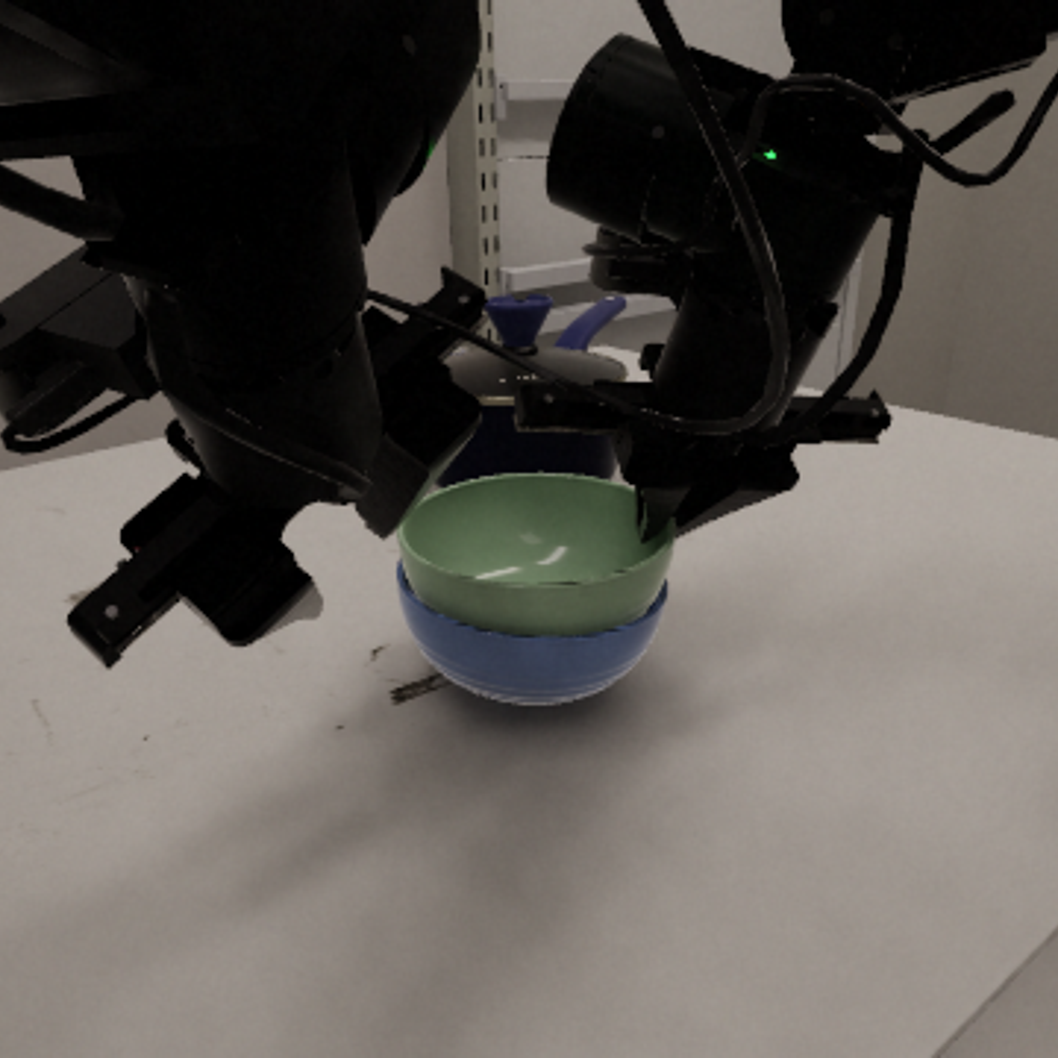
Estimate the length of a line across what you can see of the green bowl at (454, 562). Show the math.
Real size ≈ 12.2 cm
Opposite edges: (400, 555), (672, 555)
Size in the image = 672 - 400 = 272 px
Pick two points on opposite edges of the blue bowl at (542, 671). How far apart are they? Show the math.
Real size ≈ 11.1 cm
Opposite edges: (408, 627), (648, 646)
Size in the image = √((648 - 408)² + (646 - 627)²) = 241 px
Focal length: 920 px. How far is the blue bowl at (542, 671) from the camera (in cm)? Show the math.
Depth = focal length · real size / size in the image = 920 · 11.1 / 241 = 42.4 cm
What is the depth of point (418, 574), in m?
0.413
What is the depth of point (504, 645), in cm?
39.7
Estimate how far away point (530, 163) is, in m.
1.525
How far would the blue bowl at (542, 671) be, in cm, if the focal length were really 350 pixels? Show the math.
Depth = focal length · real size / size in the image = 350 · 11.1 / 241 = 16.1 cm
